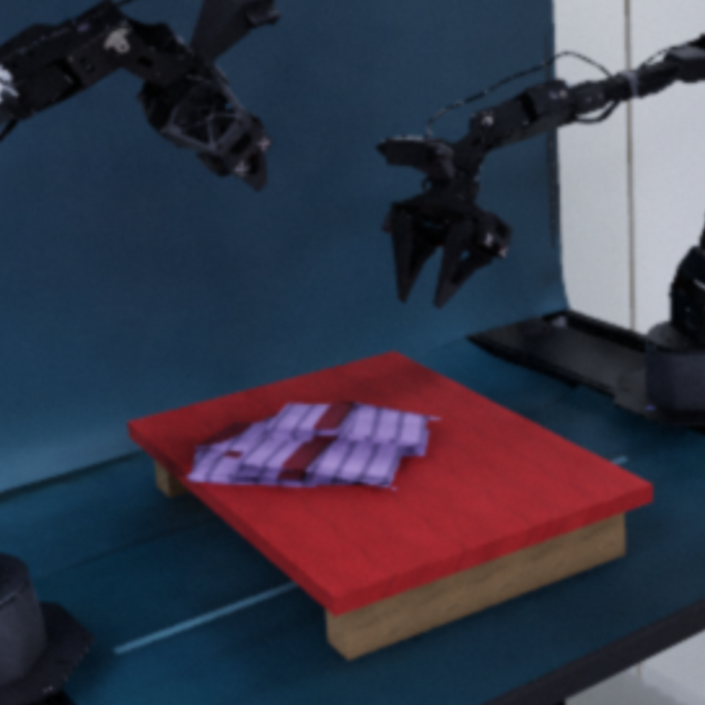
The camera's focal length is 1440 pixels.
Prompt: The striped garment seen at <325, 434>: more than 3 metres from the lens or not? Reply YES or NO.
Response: NO

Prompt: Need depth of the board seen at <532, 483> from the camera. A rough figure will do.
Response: 1.5 metres

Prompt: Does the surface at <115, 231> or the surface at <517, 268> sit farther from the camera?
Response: The surface at <517, 268>

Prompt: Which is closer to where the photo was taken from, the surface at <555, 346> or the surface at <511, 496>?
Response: The surface at <511, 496>

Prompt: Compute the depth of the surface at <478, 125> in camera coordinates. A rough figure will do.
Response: 1.6 metres

